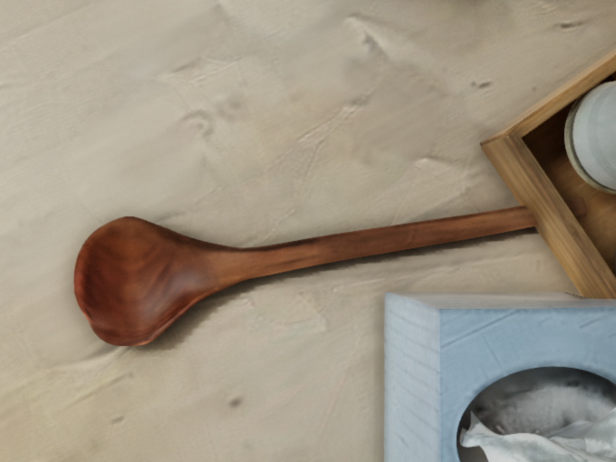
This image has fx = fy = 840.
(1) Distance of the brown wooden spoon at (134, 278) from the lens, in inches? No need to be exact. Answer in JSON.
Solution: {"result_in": 19}
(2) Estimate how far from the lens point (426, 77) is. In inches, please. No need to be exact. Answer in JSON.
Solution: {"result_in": 20}
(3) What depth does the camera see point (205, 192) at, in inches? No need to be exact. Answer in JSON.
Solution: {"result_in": 20}
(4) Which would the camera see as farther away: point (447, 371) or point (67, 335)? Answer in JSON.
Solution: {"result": "point (67, 335)"}
